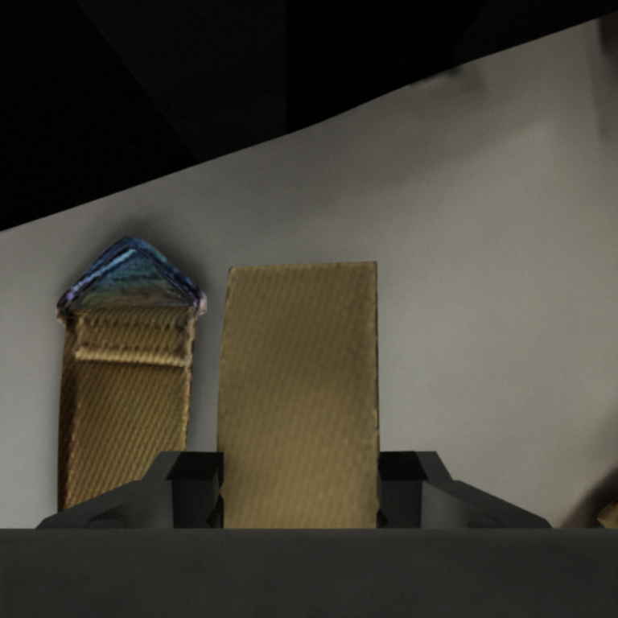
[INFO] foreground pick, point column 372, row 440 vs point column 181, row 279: point column 372, row 440
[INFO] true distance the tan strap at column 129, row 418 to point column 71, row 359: 2.6 cm
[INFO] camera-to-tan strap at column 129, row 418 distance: 17.1 cm
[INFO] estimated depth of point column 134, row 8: 37.0 cm
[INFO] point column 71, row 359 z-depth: 16.9 cm
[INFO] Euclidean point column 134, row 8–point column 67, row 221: 27.1 cm
